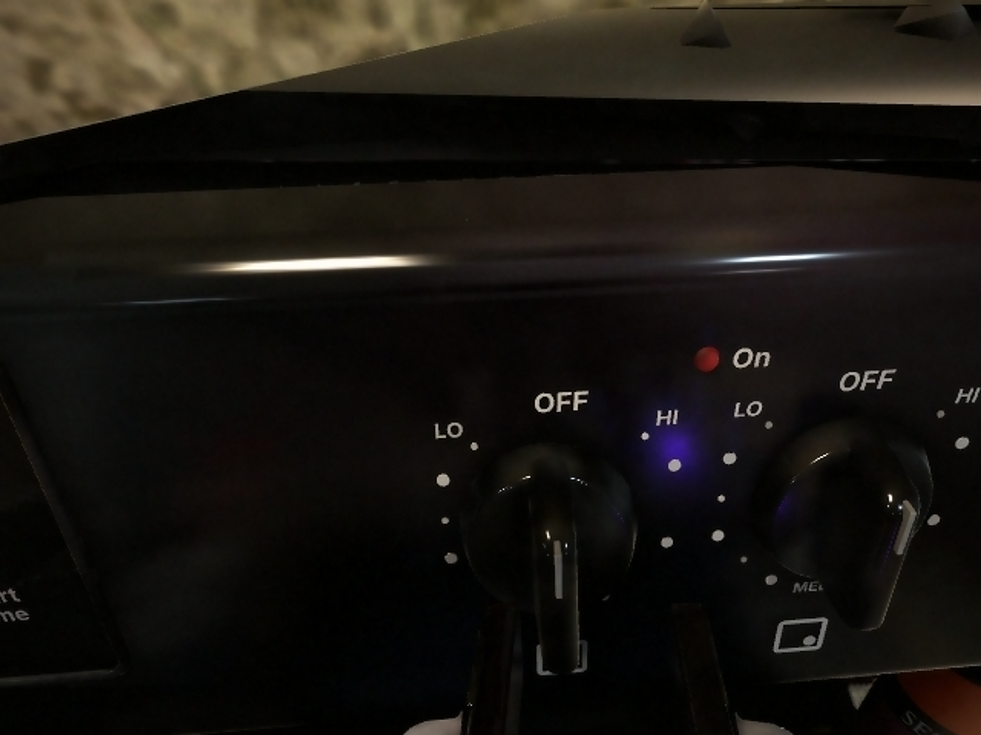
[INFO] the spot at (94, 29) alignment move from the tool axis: Left by 0.126m and up by 0.124m
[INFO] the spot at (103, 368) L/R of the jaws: Left
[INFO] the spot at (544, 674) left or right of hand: Left
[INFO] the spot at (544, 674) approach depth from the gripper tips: 0.036m
